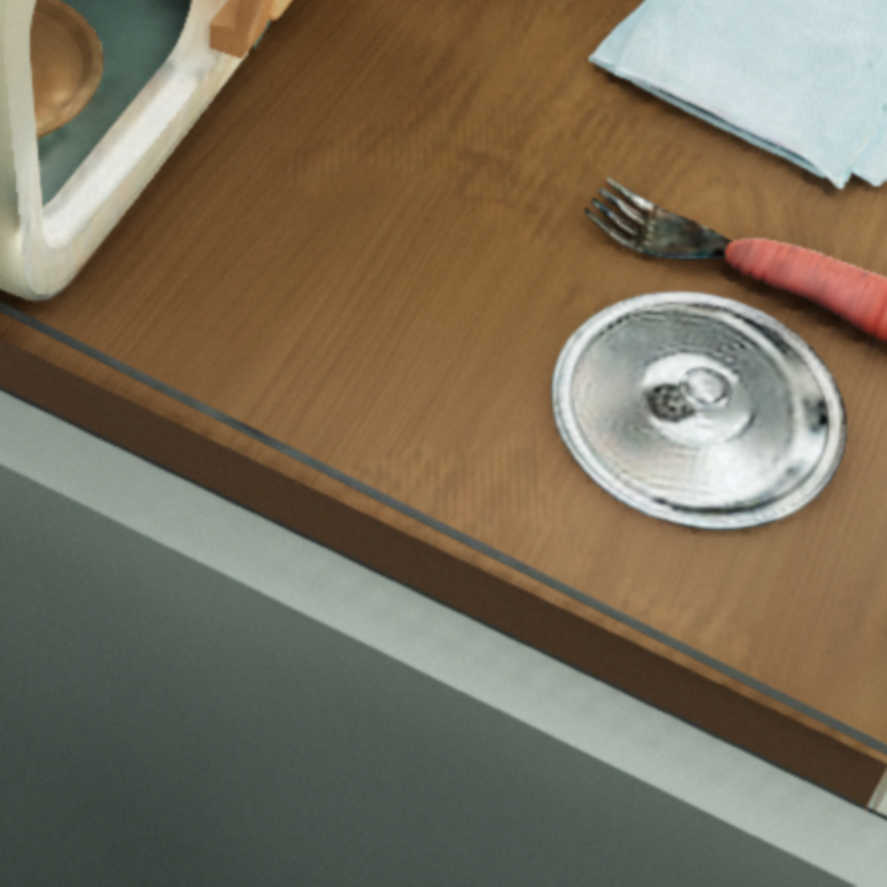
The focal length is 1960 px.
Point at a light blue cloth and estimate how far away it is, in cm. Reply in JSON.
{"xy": [851, 65], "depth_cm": 74.3}
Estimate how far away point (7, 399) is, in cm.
62.3
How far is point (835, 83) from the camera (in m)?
0.74
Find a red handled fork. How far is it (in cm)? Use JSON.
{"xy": [865, 309], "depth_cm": 64.9}
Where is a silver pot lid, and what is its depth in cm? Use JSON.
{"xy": [713, 405], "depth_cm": 61.7}
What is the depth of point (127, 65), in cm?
66.5
